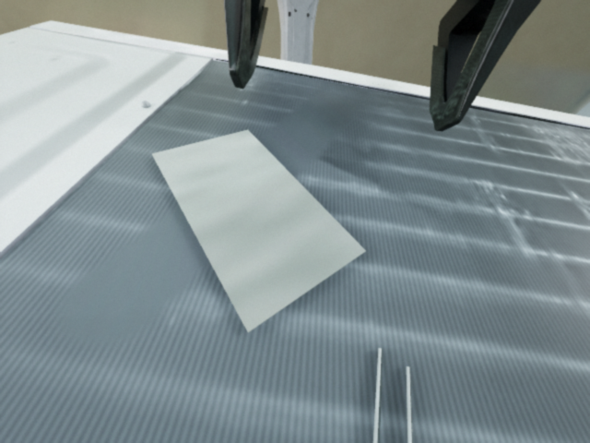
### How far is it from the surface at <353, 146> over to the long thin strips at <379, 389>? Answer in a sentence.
I'd say 11.8 centimeters.

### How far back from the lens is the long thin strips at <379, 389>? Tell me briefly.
Estimated at 5.8 centimeters.

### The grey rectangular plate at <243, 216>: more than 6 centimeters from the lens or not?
yes

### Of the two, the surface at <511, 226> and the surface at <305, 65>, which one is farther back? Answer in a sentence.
The surface at <305, 65> is more distant.

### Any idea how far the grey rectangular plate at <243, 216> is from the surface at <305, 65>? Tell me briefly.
18.2 centimeters

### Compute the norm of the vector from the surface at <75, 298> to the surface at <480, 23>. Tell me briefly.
Somewhere around 21.5 centimeters.

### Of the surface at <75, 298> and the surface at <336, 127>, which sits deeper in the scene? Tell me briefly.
the surface at <336, 127>

